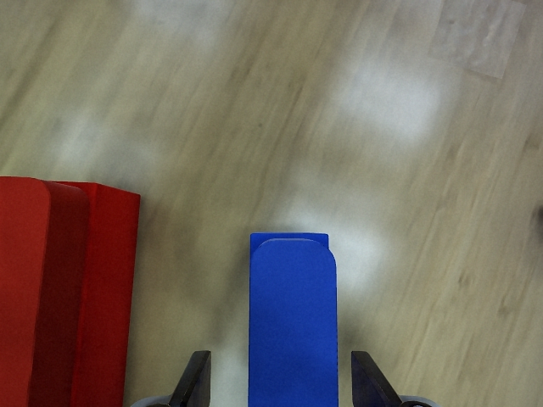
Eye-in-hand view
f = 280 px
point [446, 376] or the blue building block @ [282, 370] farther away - point [446, 376]
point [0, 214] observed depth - 9.3 cm
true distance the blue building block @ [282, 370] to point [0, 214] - 10.5 cm
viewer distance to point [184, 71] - 16.0 cm
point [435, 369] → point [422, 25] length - 18.6 cm
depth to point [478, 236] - 15.0 cm
